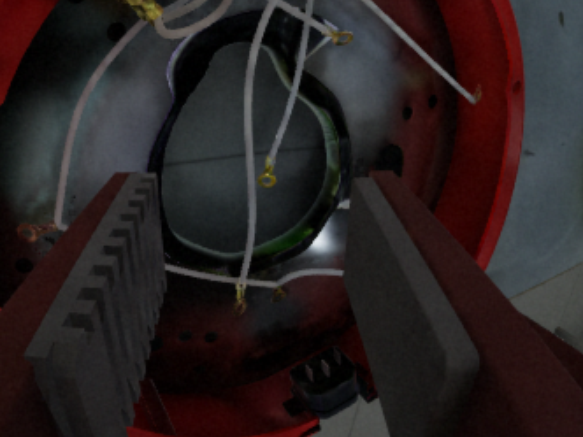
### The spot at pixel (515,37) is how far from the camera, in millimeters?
161 millimeters

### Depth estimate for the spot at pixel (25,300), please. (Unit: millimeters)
39 millimeters

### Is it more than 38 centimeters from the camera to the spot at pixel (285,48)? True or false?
false

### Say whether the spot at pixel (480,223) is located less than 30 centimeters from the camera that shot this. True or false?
true

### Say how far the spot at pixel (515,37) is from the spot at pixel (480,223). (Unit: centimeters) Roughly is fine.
9 centimeters

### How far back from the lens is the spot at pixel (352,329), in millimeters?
243 millimeters

